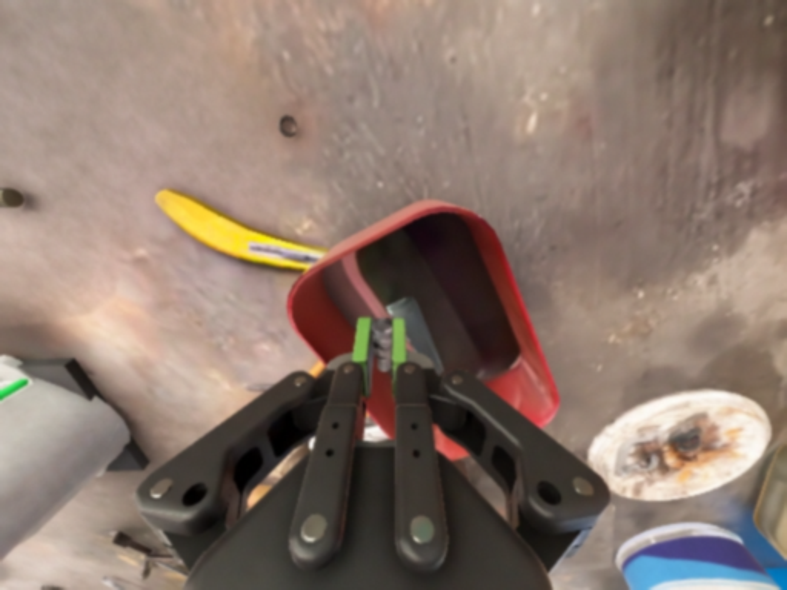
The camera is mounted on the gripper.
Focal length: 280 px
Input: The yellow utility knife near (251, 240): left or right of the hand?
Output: left
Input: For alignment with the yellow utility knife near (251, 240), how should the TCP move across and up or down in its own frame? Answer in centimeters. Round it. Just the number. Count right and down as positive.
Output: -10, -3
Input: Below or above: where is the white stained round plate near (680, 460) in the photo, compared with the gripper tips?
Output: Below
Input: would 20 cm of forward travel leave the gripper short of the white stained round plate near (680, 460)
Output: No
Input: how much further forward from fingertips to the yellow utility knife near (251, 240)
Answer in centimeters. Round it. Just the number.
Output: 8
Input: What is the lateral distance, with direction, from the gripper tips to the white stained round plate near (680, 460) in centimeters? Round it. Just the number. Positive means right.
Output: 34
